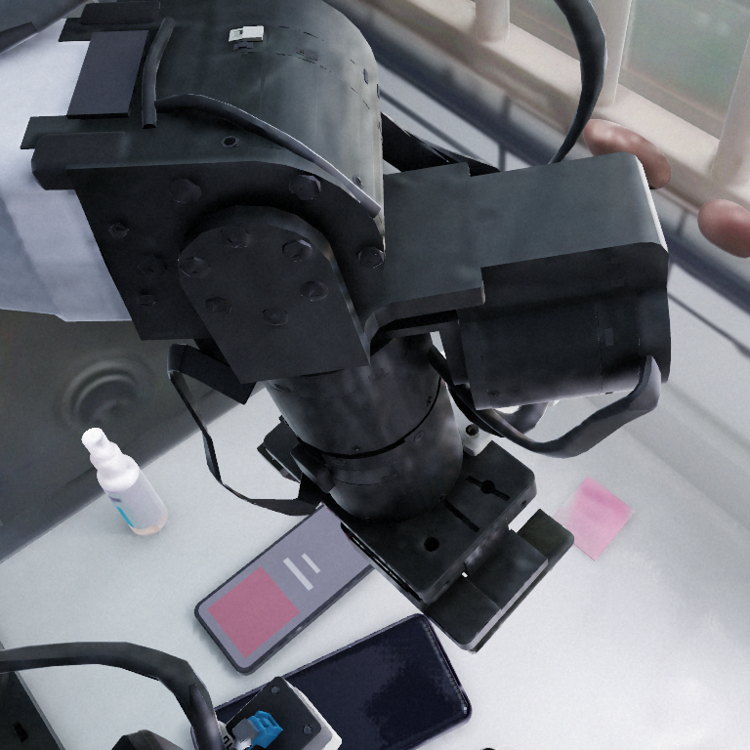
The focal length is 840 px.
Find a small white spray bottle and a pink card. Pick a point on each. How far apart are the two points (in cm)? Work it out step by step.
Small white spray bottle: pixel (129, 486), depth ~ 57.3 cm
Pink card: pixel (590, 498), depth ~ 61.7 cm
Offset in the image plane ~ 32.5 cm
Depth offset = 61.7 - 57.3 = 4.4 cm
Straight-line distance = sqrt(offset in the image plane**2 + depth offset**2) = sqrt(32.5**2 + 4.4**2) = 32.8 cm
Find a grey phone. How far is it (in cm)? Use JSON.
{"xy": [274, 591], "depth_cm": 58.4}
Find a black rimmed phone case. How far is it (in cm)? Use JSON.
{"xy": [460, 723], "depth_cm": 52.3}
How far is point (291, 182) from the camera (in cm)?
17.4
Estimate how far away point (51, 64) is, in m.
0.19
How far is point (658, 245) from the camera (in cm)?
21.6
